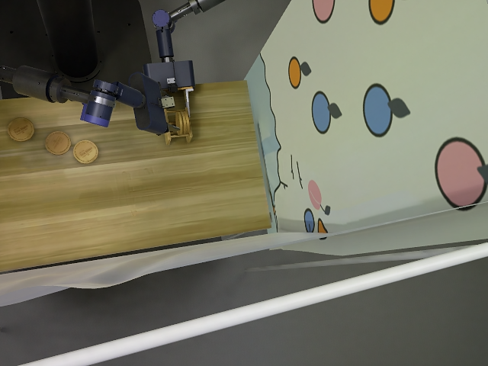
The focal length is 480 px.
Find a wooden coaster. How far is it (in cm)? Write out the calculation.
Location: (20, 132)
Endpoints: (21, 117), (21, 141)
Size in pixels = 141 - 117 = 24 px
Actual size ≈ 7.7 cm
Distance from the camera = focal length × actual size / size in pixels = 480 × 7.7 / 24 = 154.0 cm
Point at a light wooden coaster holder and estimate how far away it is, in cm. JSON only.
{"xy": [167, 138], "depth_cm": 153.6}
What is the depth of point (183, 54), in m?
2.454
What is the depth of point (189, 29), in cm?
248.9
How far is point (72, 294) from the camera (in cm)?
210.9
